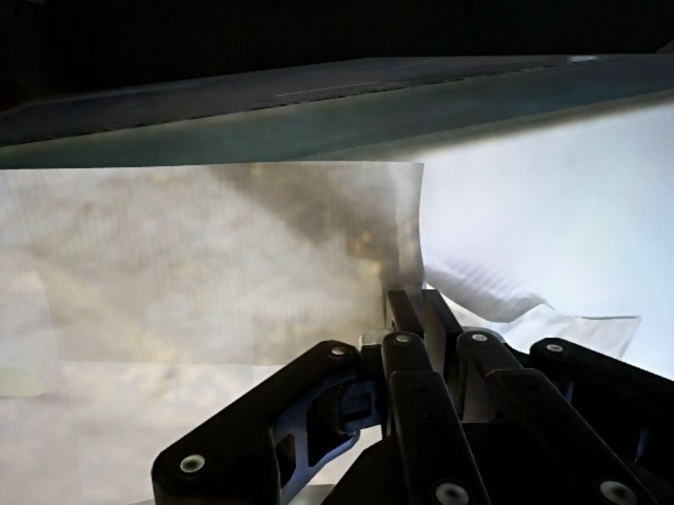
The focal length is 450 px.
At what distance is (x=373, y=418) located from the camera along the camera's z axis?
120mm

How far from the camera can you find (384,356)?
11.7 centimetres

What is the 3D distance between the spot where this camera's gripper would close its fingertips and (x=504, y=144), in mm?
105

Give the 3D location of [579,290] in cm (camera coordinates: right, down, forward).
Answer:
(15.5, 2.5, 28.8)

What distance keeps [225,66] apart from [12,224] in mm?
981

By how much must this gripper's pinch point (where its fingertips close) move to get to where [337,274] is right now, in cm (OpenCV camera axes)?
(-2.8, -1.5, 0.2)

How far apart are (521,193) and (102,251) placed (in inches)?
7.73

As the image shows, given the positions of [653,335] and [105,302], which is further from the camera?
[653,335]

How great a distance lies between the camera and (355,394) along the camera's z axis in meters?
0.116

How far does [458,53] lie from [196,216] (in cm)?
126.1

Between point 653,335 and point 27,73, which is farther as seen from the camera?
point 27,73

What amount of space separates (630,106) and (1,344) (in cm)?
31.5

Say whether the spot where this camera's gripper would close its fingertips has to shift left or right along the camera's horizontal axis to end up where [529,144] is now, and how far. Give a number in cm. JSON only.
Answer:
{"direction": "right", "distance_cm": 6.8}

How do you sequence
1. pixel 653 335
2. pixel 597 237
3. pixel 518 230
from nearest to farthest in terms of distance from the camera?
pixel 518 230 < pixel 597 237 < pixel 653 335

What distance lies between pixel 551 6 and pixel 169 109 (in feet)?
4.260

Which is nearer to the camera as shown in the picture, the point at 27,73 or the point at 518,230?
the point at 518,230

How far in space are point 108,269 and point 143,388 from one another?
5.5 cm

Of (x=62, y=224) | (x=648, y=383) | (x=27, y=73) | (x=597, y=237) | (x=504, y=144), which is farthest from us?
(x=27, y=73)

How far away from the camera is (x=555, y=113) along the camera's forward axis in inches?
9.71

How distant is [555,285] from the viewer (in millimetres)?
276

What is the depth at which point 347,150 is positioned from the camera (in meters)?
0.210

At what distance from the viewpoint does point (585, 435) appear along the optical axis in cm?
8.1

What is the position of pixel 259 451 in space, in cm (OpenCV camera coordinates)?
(-1.4, 3.7, 8.4)

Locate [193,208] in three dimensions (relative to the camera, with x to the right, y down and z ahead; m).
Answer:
(-0.050, -0.015, 0.155)

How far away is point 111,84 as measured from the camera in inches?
37.49

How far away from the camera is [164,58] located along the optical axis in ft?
3.192

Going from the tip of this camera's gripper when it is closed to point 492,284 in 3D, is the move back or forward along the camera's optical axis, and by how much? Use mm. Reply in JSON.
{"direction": "forward", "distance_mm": 83}
